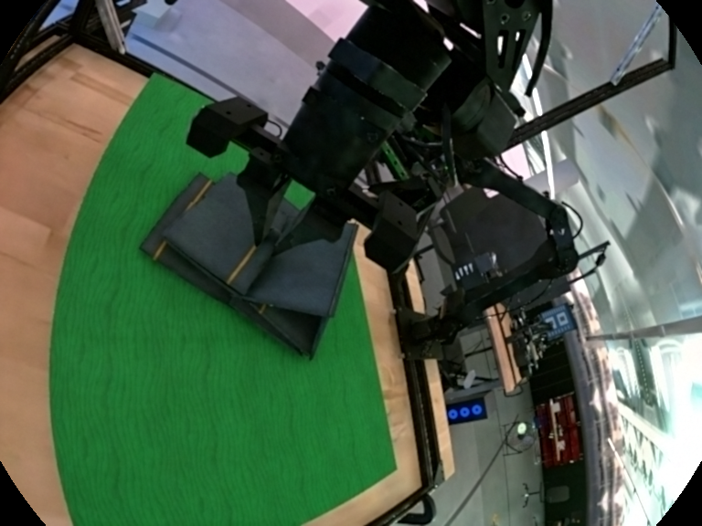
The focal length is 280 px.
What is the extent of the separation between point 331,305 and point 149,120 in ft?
0.900

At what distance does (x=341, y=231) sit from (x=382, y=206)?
0.109 feet

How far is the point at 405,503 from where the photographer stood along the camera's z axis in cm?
37.4

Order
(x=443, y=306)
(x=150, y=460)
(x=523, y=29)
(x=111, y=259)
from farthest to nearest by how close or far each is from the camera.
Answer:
(x=443, y=306) > (x=111, y=259) > (x=150, y=460) > (x=523, y=29)

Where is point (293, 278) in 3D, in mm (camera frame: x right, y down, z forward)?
(-48, 14, 231)

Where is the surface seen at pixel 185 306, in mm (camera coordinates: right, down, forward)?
(-134, 35, 194)

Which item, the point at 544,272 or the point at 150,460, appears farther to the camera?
the point at 544,272

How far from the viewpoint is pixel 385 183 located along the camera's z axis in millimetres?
326

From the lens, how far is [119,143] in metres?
0.181

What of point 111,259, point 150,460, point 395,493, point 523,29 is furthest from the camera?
point 395,493

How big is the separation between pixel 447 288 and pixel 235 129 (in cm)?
204.9

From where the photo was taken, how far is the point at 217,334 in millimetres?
208

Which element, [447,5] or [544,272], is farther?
[544,272]

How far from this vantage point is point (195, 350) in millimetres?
187

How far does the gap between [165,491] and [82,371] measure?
9.9 centimetres

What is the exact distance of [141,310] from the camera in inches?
6.41

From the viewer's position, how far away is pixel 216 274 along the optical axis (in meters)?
0.200

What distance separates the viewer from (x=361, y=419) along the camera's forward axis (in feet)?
0.961

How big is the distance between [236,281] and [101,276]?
0.363 feet

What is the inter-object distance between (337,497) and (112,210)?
1.117ft

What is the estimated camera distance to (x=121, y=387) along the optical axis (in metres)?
0.128

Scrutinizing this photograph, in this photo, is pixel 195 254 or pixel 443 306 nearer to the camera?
pixel 195 254

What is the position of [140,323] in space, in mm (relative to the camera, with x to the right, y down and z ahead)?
(-154, 44, 159)
